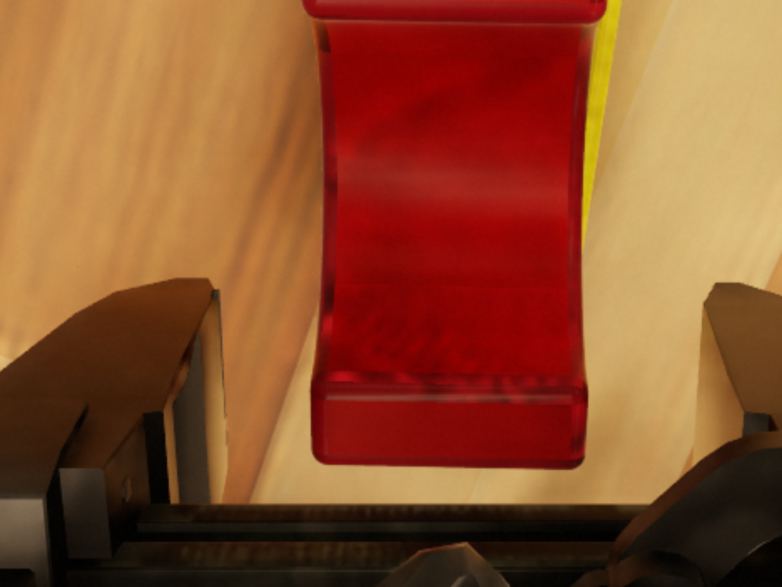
**Question:** What about the red block @ <451, 198>, within 0.041m of the jaw tips?
Options: No | Yes
**Answer:** Yes

